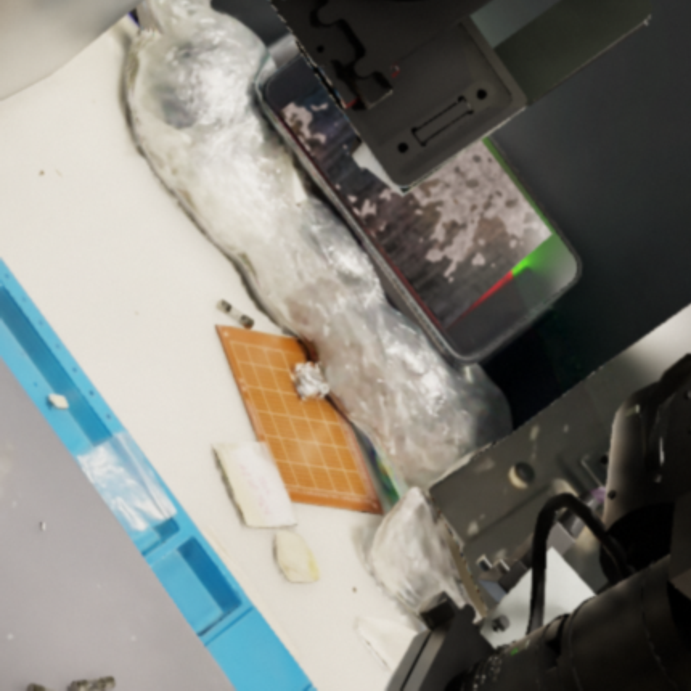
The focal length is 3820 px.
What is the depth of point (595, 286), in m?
1.77
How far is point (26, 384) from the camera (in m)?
1.57
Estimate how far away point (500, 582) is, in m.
1.35
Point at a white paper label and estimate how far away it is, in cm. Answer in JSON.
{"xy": [257, 478], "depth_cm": 165.7}
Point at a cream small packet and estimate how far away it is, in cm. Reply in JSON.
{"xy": [294, 571], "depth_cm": 164.2}
